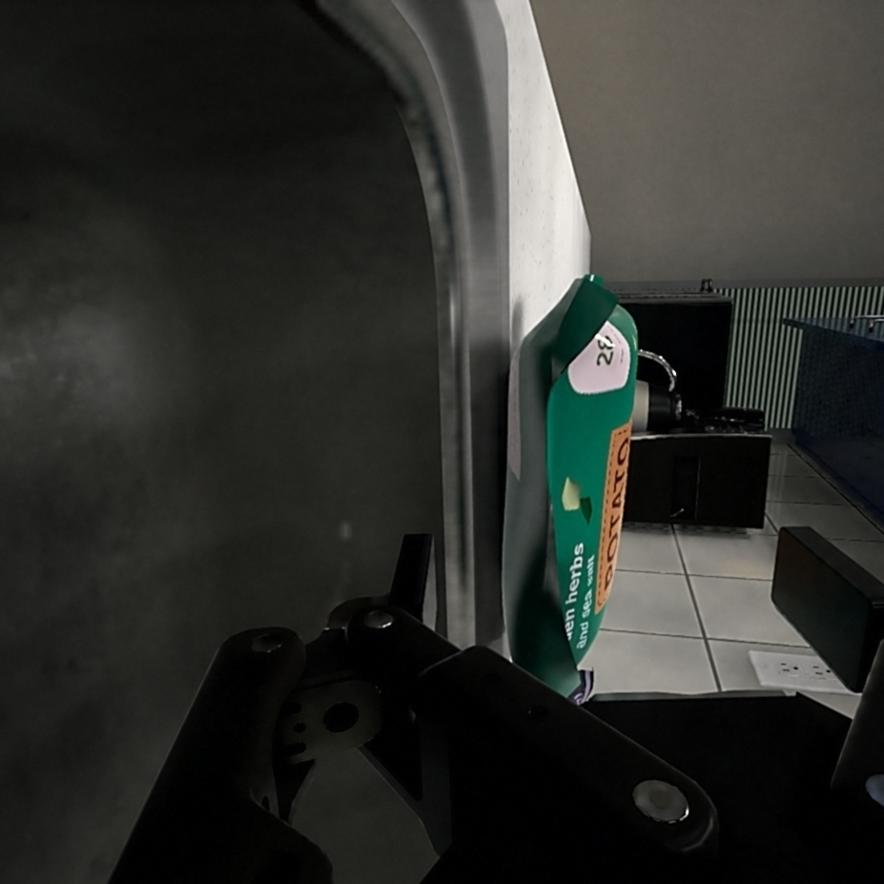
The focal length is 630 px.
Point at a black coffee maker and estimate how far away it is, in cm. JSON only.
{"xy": [717, 462], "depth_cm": 119.1}
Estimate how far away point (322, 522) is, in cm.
21.3
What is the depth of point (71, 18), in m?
0.094
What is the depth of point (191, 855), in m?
0.067
